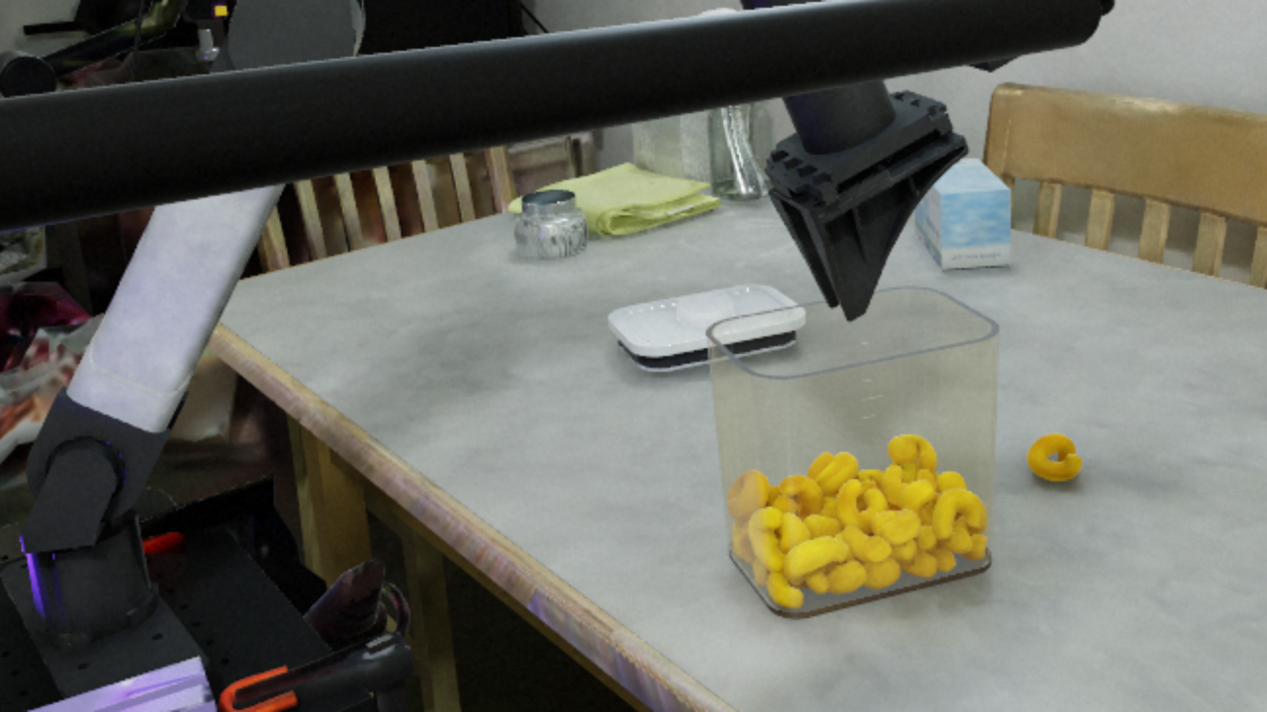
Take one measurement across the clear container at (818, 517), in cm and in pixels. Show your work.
Actual span ≈ 16.0 cm
Edges: (719, 466), (994, 438)
Span in the image = sqrt((994 - 719)^2 + (466 - 438)^2) = 276 px
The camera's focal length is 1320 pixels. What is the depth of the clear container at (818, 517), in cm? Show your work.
Distance = focal length * actual span / span in the image = 1320 * 16.0 / 276 = 76.5 cm
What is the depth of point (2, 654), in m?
0.780
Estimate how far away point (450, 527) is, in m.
0.920
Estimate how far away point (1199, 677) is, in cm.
68.2
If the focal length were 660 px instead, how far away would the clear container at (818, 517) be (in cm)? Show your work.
Distance = focal length * actual span / span in the image = 660 * 16.0 / 276 = 38.3 cm
